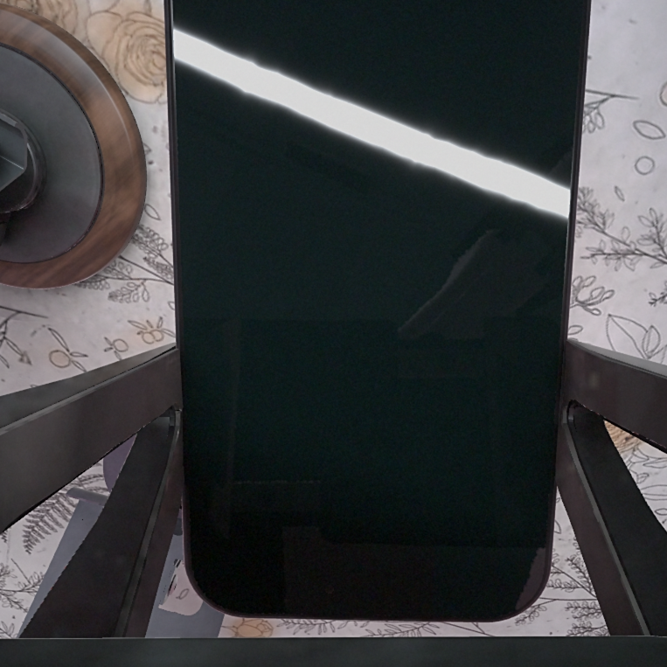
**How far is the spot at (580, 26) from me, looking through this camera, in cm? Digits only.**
8.4

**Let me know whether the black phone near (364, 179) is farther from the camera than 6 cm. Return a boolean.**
True

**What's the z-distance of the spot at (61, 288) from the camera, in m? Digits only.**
0.200

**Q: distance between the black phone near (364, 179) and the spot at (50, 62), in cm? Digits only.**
13.4

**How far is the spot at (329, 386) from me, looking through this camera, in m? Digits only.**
0.093

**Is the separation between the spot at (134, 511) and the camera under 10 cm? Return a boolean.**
True

